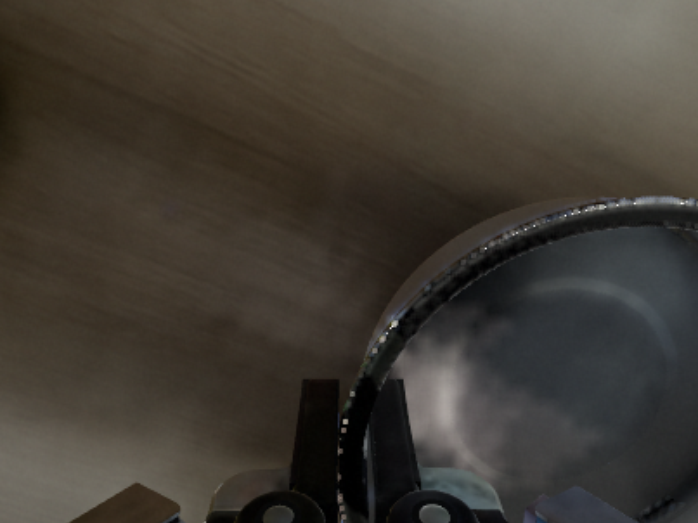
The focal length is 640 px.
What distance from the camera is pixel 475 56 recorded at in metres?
0.151

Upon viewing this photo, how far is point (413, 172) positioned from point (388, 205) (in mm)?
10

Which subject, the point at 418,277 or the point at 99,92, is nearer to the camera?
the point at 418,277

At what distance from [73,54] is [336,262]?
0.078 metres

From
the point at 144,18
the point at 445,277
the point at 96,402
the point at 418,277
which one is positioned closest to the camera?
the point at 445,277

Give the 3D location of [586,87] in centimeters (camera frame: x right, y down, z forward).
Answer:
(5.7, -4.1, 15.4)

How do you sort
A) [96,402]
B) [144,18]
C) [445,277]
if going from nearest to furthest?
1. [445,277]
2. [144,18]
3. [96,402]

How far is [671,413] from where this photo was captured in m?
0.144

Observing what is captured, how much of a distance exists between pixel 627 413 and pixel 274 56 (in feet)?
0.377

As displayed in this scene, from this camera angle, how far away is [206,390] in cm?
17.4

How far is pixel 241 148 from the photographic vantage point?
0.155m

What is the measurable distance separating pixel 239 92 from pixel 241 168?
18 millimetres

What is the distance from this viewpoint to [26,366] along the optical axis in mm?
169

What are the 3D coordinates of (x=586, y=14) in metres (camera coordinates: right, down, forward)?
(0.055, -0.057, 0.149)

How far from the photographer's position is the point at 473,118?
0.509 feet

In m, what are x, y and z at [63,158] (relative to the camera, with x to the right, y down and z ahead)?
(-0.069, -0.025, 0.153)

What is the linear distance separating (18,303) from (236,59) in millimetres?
84

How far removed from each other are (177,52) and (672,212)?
0.109 m

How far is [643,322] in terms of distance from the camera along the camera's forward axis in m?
0.137

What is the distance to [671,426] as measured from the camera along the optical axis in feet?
0.476

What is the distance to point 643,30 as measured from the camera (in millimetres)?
151

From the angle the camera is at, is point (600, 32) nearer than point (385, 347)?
No

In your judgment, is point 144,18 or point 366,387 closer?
point 366,387
